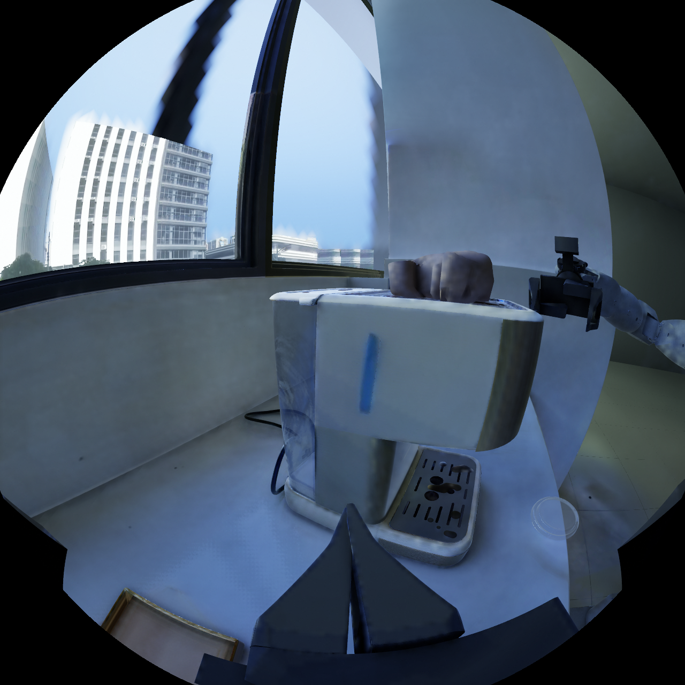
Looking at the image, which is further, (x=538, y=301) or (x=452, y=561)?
(x=538, y=301)

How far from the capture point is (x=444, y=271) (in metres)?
0.174

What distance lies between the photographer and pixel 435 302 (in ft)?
0.557

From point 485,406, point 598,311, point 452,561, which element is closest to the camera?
point 485,406

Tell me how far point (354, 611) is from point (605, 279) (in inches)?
25.19

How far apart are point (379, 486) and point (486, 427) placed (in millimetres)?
123

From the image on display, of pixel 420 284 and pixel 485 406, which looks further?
pixel 420 284

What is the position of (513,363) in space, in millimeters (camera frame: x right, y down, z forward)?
(114, 14, 145)

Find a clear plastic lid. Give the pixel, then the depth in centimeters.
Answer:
(551, 520), 21.1 centimeters

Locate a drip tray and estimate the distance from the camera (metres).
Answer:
(421, 530), 0.226 metres

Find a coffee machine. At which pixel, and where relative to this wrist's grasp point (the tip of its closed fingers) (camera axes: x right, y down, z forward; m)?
[425, 385], offset (0.057, -0.047, 0.079)

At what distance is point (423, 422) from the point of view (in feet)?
0.607

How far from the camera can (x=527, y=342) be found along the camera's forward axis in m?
0.141

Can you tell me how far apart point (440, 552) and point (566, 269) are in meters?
0.456

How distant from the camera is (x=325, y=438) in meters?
0.237

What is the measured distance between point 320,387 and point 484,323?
145 mm

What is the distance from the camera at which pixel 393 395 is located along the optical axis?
0.193 m

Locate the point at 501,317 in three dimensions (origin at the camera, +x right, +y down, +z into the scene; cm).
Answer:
(10.3, -1.6, 14.3)

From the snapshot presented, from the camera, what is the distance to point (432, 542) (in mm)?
206

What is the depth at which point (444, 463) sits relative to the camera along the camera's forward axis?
338 millimetres
